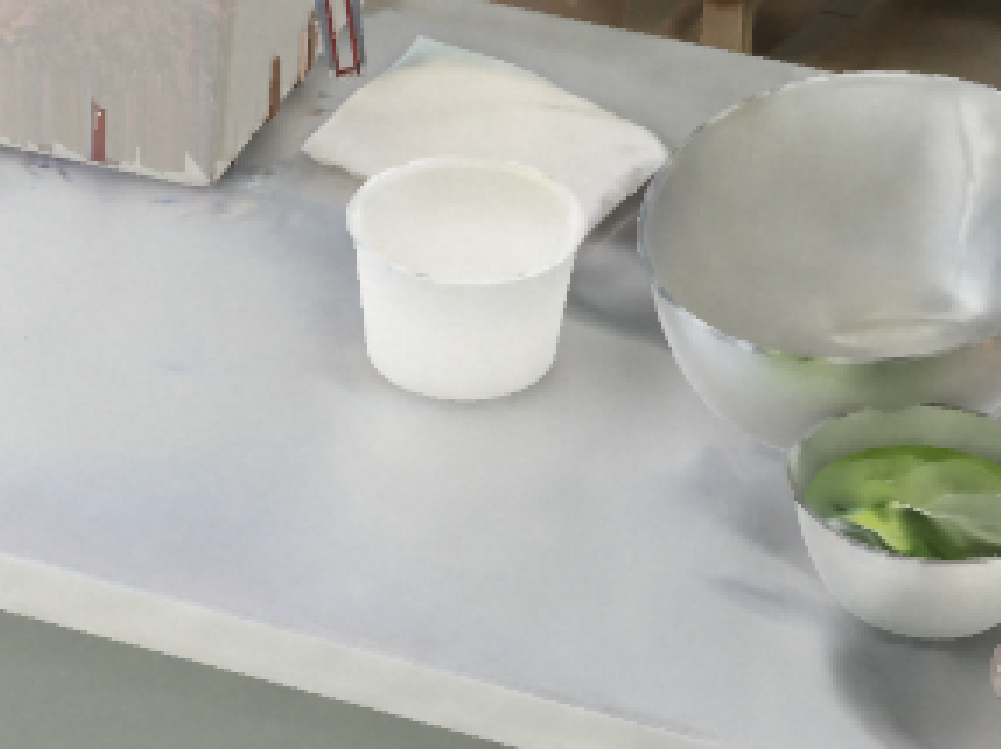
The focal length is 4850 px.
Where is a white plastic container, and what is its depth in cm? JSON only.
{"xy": [519, 229], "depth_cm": 291.5}
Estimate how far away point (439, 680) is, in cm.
263.3
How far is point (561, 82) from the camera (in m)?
3.16
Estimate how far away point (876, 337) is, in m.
2.89
